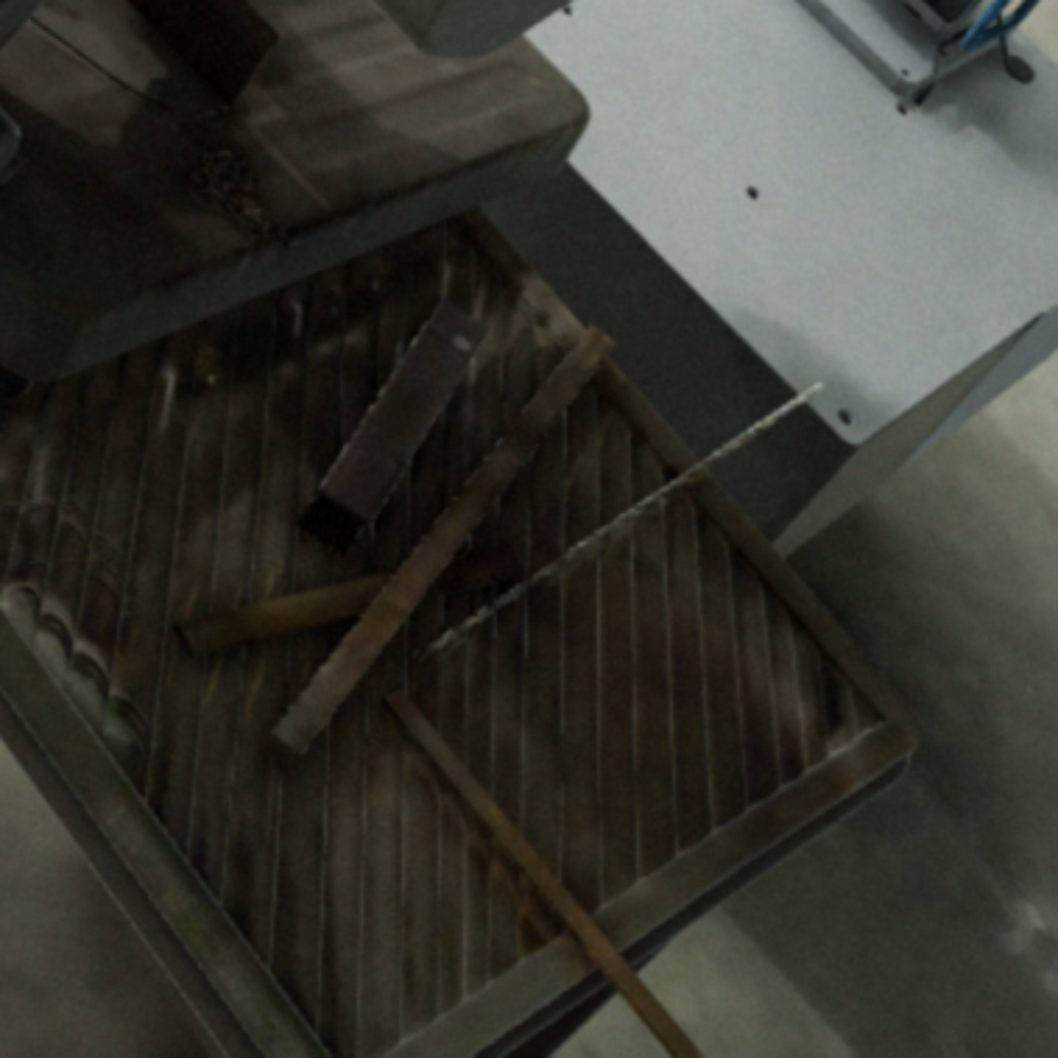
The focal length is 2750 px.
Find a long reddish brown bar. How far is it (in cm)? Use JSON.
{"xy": [375, 475], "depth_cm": 128.2}
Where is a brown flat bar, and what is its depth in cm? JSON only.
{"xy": [593, 947], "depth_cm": 117.5}
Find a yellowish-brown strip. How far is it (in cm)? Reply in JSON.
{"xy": [325, 607], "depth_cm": 124.3}
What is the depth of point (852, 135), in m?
2.00
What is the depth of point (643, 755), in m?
1.28
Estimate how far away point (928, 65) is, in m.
2.08
